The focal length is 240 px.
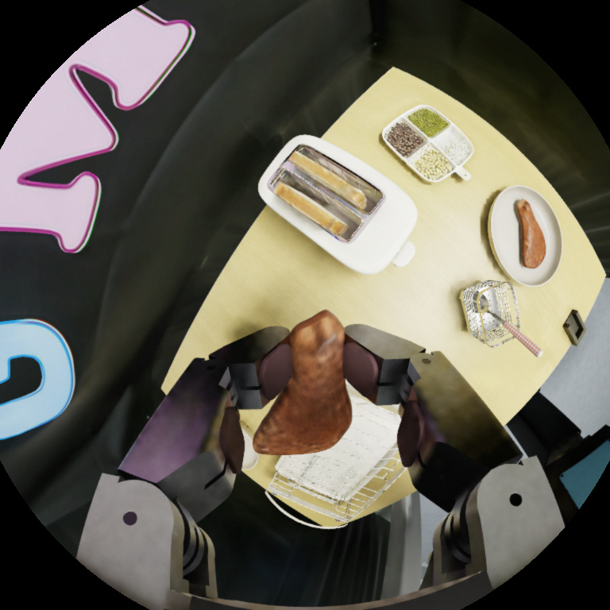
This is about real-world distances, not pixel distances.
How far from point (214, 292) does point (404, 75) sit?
74.2cm

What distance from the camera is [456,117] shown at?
13.11 inches

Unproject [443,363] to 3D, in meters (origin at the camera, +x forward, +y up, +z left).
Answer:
(0.102, -0.029, -0.070)

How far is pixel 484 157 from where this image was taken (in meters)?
0.334

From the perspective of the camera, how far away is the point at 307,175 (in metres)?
0.293

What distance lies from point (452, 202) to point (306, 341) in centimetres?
43.8

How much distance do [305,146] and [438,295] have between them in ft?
1.176

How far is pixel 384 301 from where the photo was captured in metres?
0.446

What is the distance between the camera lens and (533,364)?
0.354 meters

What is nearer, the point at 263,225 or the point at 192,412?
the point at 192,412

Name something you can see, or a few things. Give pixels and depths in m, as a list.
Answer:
- white divided tray (452, 126): 0.329 m
- wire utensil basket (488, 323): 0.373 m
- brown meat slice (321, 390): 0.154 m
- bread slice (359, 197): 0.257 m
- white dish rack (297, 499): 0.493 m

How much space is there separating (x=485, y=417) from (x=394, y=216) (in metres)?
0.260

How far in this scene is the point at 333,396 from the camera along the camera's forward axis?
15.6cm

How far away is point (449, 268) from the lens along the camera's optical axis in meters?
0.399

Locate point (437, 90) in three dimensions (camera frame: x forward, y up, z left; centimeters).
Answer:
(32.9, 51.1, -31.5)

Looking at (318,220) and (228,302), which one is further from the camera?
(228,302)

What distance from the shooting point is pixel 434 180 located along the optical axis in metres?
0.362

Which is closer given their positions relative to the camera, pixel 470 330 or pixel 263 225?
pixel 470 330
